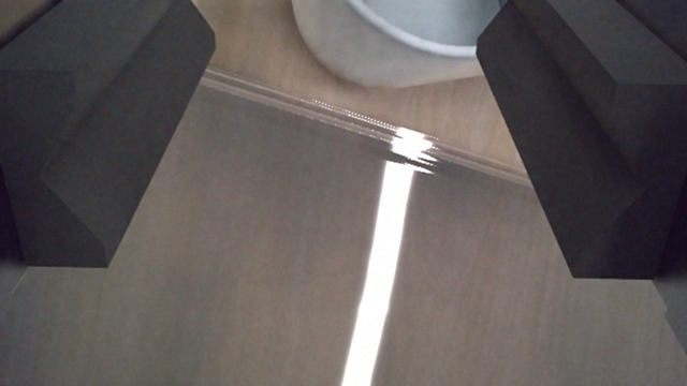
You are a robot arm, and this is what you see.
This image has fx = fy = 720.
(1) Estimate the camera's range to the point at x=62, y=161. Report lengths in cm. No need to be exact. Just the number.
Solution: 7
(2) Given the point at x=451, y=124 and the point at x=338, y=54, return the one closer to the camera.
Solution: point at x=338, y=54
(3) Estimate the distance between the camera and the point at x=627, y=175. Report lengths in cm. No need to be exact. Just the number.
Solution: 6
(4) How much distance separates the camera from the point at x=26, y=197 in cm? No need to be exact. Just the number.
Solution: 6
